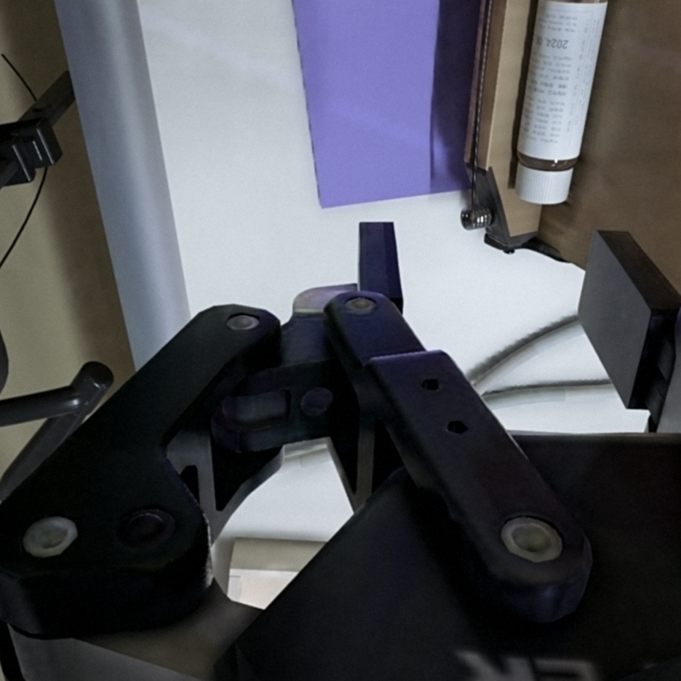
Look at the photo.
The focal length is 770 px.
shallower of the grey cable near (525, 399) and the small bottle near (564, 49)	the small bottle
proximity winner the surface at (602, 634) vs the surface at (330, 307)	the surface at (602, 634)
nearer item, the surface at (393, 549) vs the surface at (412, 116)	the surface at (393, 549)
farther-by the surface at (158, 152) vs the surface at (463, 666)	11in
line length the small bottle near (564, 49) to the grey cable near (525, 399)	7in
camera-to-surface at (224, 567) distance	18in
